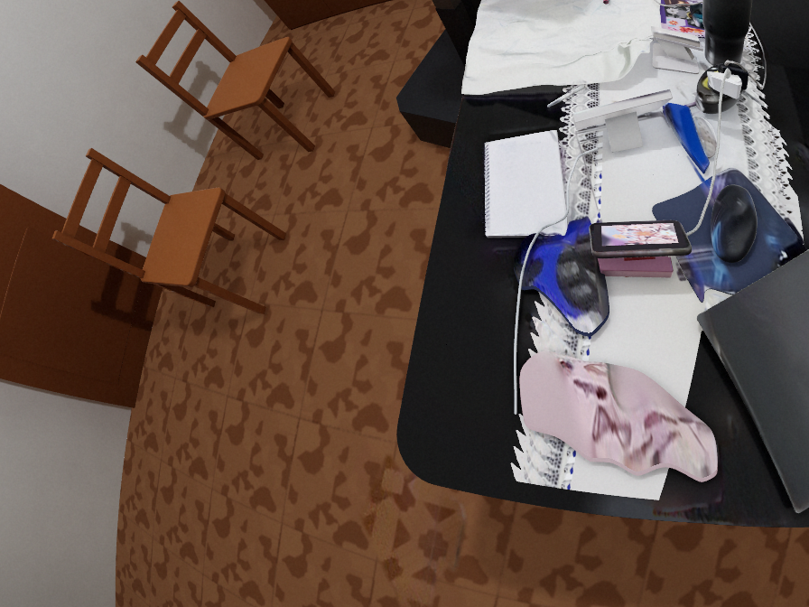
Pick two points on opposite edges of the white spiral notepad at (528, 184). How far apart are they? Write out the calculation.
Real span ≈ 15.3 cm
Opposite edges: (482, 190), (563, 180)
Span in the image = √((563 − 482)² + (190 − 180)²) = 82 px
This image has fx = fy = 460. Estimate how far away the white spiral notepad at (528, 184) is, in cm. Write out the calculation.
Depth = focal length × real span ÷ span in the image = 460 × 15.3 ÷ 82 = 85.8 cm
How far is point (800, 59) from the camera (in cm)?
68.3
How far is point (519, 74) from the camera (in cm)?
88.6
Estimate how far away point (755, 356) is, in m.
0.563
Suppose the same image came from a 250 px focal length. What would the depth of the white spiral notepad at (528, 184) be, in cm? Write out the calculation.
Depth = focal length × real span ÷ span in the image = 250 × 15.3 ÷ 82 = 46.6 cm
